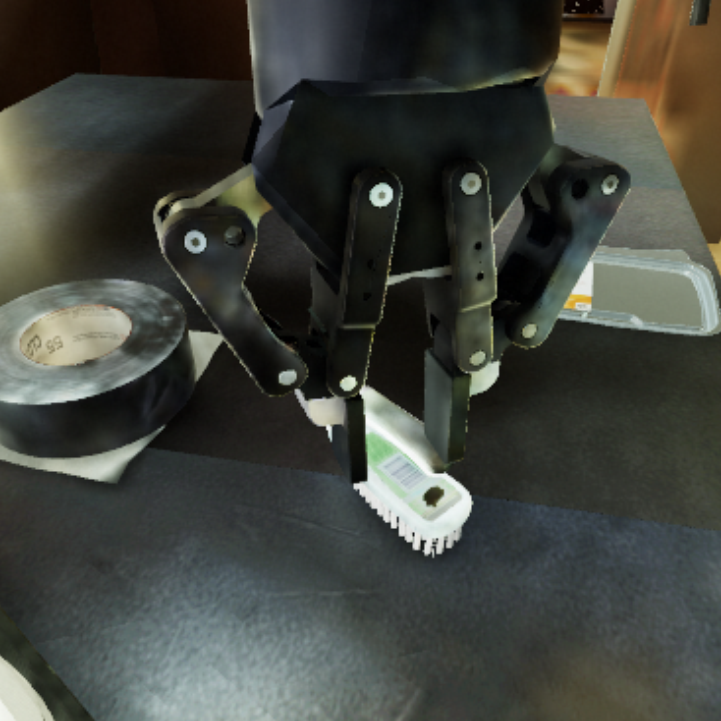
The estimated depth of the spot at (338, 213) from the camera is 0.175 metres.
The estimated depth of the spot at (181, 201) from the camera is 0.174 metres.
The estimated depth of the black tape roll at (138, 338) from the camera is 0.450 metres.
